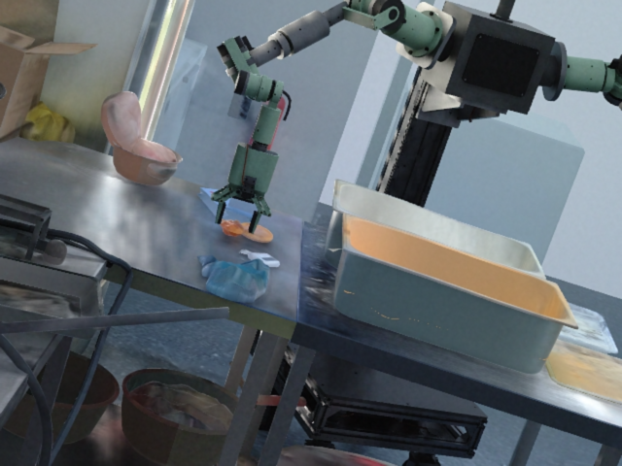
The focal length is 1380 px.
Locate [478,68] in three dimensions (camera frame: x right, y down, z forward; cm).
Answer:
(44.9, -44.1, 368.4)

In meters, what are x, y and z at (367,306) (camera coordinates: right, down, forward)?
(0.121, 0.156, 2.932)

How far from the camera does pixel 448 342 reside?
2.948 metres

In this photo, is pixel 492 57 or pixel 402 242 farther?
pixel 492 57

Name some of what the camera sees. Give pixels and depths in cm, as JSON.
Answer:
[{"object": "bowl", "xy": [134, 163], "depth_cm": 336.1}, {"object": "hose", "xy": [122, 263], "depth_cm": 276.9}, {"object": "yellow cloth", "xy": [47, 127], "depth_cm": 349.6}, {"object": "flour tray", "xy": [517, 258], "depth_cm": 350.2}, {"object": "breading tray", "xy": [392, 260], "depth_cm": 320.0}]

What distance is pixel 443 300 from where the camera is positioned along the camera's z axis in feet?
9.574

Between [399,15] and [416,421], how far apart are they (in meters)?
1.259

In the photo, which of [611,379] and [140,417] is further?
[140,417]

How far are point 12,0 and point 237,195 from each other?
0.823m

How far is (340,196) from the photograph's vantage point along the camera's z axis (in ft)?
11.400

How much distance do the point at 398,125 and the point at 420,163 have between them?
0.427 ft

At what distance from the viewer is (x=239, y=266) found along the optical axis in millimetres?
2923

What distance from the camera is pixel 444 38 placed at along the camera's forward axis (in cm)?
360.8

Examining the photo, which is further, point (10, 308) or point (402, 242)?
point (402, 242)

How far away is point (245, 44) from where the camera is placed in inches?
134.78

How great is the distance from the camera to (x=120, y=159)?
132.93 inches

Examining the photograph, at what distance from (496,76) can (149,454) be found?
1.359m

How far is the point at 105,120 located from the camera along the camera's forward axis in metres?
3.385
